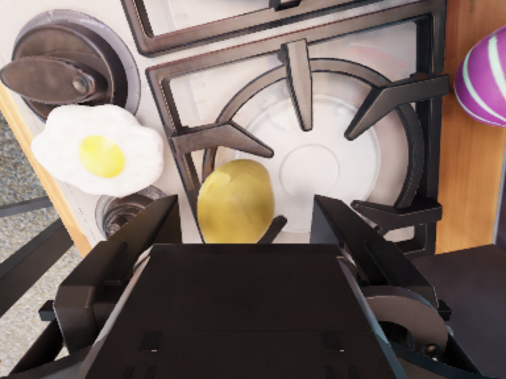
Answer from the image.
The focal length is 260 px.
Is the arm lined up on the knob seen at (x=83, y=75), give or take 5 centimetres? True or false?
false

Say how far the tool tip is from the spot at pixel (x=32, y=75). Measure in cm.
10.5 centimetres

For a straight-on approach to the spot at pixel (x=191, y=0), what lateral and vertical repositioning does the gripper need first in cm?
2.4 centimetres to the left / 9.1 centimetres up

